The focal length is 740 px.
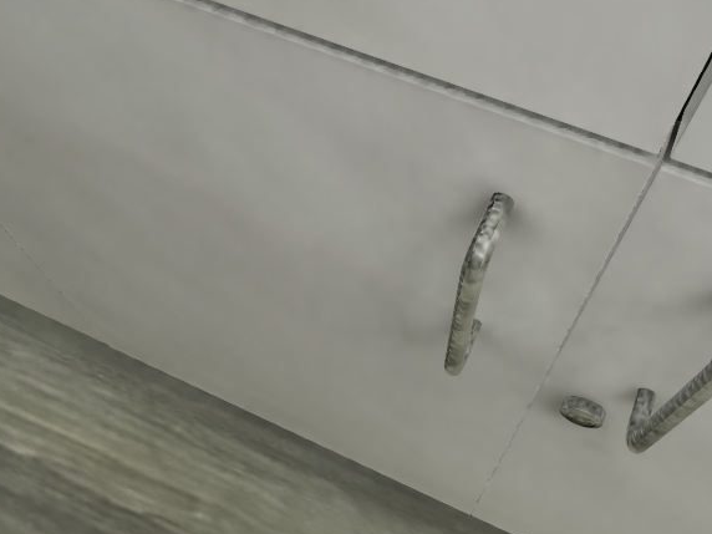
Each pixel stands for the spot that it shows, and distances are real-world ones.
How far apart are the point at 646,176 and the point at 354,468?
66.0 cm

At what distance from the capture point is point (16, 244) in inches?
23.35

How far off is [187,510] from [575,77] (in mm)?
723

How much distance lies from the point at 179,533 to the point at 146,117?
0.592 metres

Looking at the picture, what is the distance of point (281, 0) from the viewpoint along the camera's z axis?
8.26 inches

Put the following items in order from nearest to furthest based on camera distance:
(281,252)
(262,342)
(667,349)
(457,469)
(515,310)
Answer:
(667,349) < (515,310) < (281,252) < (262,342) < (457,469)

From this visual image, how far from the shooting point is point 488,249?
0.230m

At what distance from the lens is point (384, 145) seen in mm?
246

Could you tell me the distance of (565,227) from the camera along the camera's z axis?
0.778 ft

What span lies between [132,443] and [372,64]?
711mm

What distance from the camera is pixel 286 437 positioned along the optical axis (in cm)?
82.8

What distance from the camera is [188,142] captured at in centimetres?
31.0

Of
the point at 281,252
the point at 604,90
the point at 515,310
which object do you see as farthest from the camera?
the point at 281,252

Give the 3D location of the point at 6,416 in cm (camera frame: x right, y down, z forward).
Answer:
(-38.5, 16.4, 85.4)

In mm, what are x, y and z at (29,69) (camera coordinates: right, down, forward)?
(-139, -84, 320)

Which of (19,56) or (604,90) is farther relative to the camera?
(19,56)

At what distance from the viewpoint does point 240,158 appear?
0.986 ft

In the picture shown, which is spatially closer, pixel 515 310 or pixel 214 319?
pixel 515 310

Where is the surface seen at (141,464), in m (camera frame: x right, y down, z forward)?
(-0.230, 0.212, 0.822)

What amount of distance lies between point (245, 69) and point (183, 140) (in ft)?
0.244

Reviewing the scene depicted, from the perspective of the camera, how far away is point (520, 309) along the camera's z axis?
0.983 feet

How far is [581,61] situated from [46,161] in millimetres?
317

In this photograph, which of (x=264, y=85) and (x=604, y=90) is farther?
(x=264, y=85)
